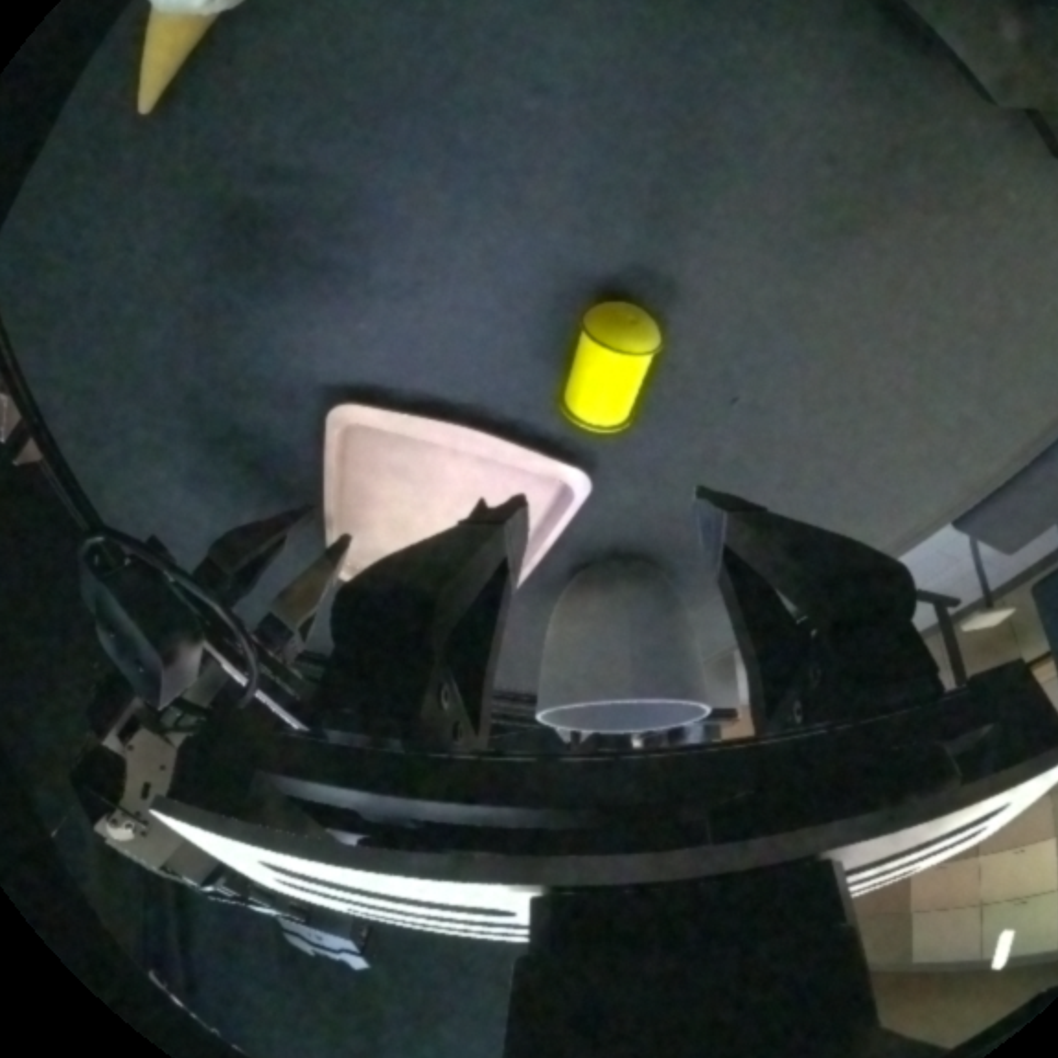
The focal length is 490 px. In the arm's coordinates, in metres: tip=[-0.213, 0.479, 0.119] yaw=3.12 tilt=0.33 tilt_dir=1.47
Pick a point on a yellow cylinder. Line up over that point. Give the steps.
Yellow cylinder: pixel (621, 346)
Spot straight below the gripper: (605, 385)
Error right in the image ~ 0.006 m
Error up in the image ~ 0.019 m
Image right, in the arm's axes = (cos(yaw), sin(yaw)) = (cos(3.12), sin(3.12)) = (-1.000, 0.022)
Image up, in the arm's axes = (-sin(yaw), cos(yaw)) = (-0.022, -1.000)
Move = error right * image right + error up * image up = 0.006 * (-1.000, 0.022) + 0.019 * (-0.022, -1.000) = (-0.006, -0.019) m
Goal = tip + move = (-0.213, 0.479) + (-0.006, -0.019) = (-0.219, 0.460) m
Length of the move = sqrt((-0.006)**2 + (-0.019)**2) = 0.01992 m
Lined up already (within 0.02 m)? 0.01992 < 0.02, so yes
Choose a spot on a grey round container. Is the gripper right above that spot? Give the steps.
Grey round container: pixel (597, 683)
Spot straight below the gripper: (605, 385)
Error right in the image ~ -0.002 m
Error up in the image ~ -0.171 m
Image right, in the arm's axes = (cos(yaw), sin(yaw)) = (cos(3.12), sin(3.12)) = (-1.000, 0.022)
Image up, in the arm's axes = (-sin(yaw), cos(yaw)) = (-0.022, -1.000)
Move = error right * image right + error up * image up = -0.002 * (-1.000, 0.022) + (-0.171) * (-0.022, -1.000) = (0.006, 0.171) m
Goal = tip + move = (-0.213, 0.479) + (0.006, 0.171) = (-0.207, 0.650) m
Length of the move = sqrt(0.006**2 + 0.171**2) = 0.171 m
Lined up (within 0.02 m)? 0.171 >= 0.02, so no
